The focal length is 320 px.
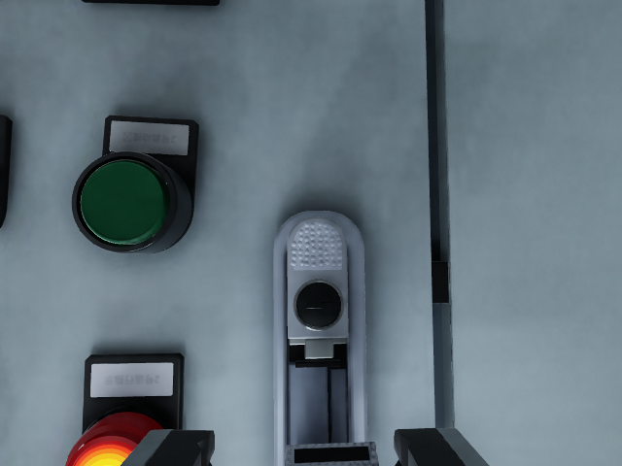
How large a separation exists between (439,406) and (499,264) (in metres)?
0.057

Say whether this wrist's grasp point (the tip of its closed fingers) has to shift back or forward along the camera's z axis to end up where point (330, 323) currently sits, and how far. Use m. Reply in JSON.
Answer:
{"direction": "forward", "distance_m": 0.021}

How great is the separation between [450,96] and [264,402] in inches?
5.03

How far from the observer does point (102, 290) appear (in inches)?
4.26

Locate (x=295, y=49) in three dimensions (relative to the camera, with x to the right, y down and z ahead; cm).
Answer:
(-0.5, -6.7, 11.6)

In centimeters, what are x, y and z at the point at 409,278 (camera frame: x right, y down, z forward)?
(3.5, 1.6, 11.3)

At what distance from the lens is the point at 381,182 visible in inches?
4.52

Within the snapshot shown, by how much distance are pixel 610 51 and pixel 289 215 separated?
13.8 cm

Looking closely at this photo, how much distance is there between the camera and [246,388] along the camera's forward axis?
0.108 m

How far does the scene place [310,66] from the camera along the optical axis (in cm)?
11.6

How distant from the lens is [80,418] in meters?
0.105

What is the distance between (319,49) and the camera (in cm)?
11.7

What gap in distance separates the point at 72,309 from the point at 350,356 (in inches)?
3.72

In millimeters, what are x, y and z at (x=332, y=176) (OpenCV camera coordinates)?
(8, -20, 114)

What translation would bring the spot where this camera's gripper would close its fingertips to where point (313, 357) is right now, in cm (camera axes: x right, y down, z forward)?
(0.2, -1.6, 2.3)

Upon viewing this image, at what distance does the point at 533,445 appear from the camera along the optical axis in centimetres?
11.2

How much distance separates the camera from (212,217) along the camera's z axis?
11.1cm

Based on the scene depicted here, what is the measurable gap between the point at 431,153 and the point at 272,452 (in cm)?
12.2

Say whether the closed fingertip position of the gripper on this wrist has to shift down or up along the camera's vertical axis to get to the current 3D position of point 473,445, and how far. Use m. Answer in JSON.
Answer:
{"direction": "down", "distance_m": 0.018}

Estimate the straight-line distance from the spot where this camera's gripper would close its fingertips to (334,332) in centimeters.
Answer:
3.4

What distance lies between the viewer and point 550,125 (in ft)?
0.390

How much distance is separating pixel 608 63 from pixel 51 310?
221 millimetres
